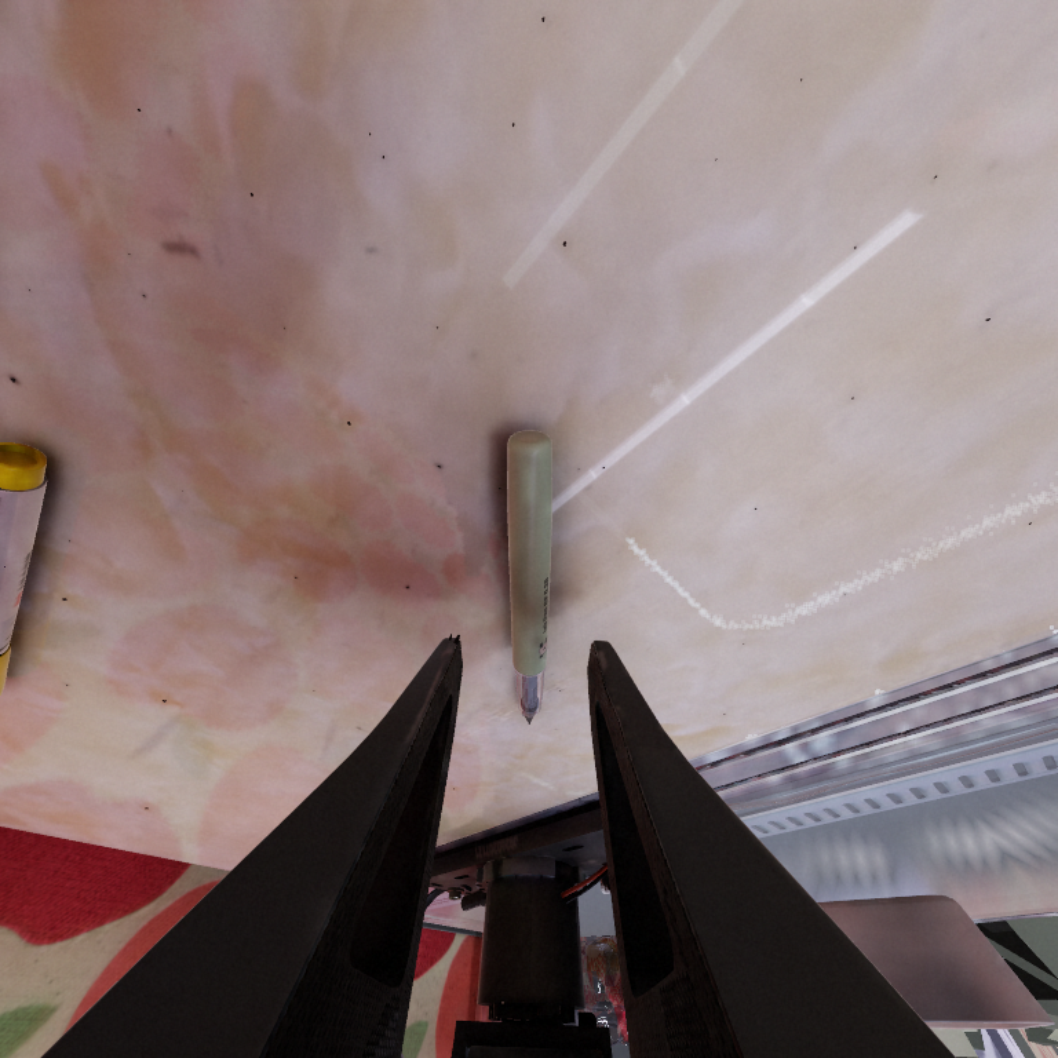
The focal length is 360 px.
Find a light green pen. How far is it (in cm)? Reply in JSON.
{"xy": [529, 644], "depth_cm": 11.0}
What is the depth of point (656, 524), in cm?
9.9
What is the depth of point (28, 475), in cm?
8.5
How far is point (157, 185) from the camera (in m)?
0.060
